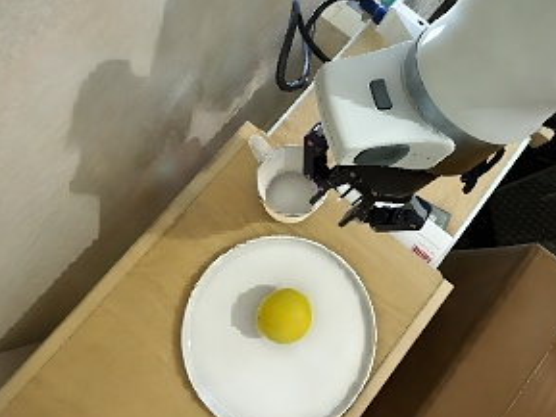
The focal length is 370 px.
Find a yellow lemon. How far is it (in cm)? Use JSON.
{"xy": [289, 323], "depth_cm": 46.1}
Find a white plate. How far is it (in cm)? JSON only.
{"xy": [239, 373], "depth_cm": 50.6}
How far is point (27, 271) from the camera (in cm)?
55.1
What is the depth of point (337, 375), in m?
0.511
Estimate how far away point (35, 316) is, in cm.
66.9
